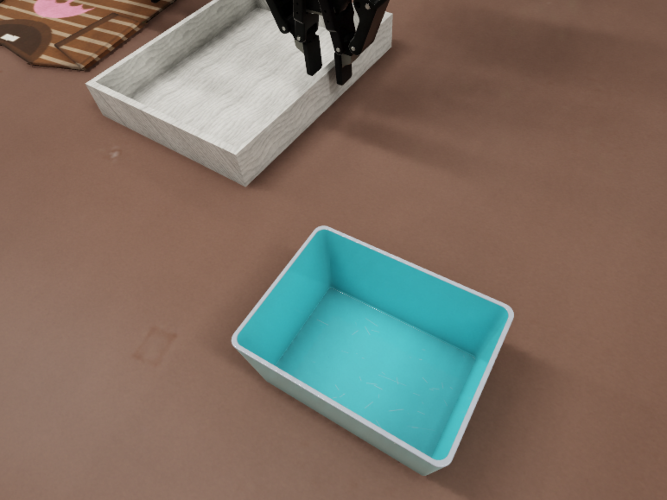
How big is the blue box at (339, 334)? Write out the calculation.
Physical span ~ 14.8 cm
Edge pixels: (260, 300), (479, 396)
Apparent span = sqrt((479 - 260)**2 + (396 - 300)**2) = 239 px
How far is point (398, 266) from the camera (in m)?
0.321
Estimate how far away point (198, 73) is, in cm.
58.1
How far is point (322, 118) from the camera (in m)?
0.521
